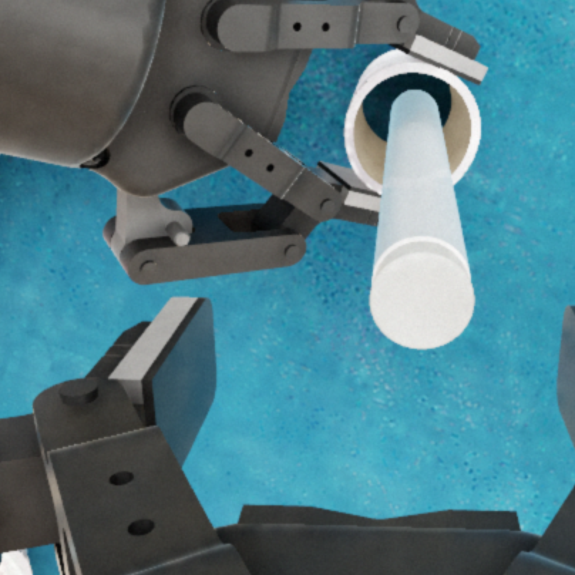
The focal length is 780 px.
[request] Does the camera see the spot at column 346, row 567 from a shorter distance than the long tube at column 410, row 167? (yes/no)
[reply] yes
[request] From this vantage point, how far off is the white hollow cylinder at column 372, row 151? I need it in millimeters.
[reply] 304 mm
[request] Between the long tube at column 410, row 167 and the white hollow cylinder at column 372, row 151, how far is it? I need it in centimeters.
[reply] 9.8 cm
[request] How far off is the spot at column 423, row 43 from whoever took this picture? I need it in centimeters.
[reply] 24.1 cm
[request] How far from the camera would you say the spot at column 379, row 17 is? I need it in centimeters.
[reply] 22.7 cm
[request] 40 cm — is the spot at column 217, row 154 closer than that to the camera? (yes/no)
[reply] yes
